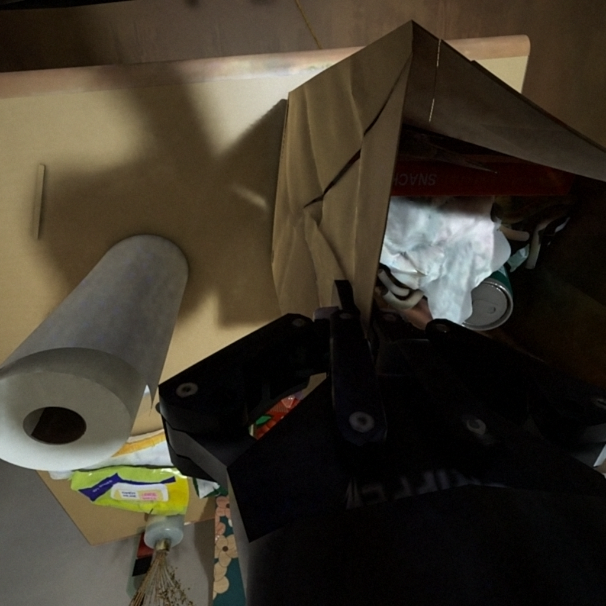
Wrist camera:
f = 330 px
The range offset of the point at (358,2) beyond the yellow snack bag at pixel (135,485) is 371 millimeters.
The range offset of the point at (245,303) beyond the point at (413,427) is 474 millimeters.
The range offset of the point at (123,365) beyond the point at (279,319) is 165 millimeters.
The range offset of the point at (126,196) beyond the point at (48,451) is 177 millimeters.
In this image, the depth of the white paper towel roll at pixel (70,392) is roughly 251 millimeters.
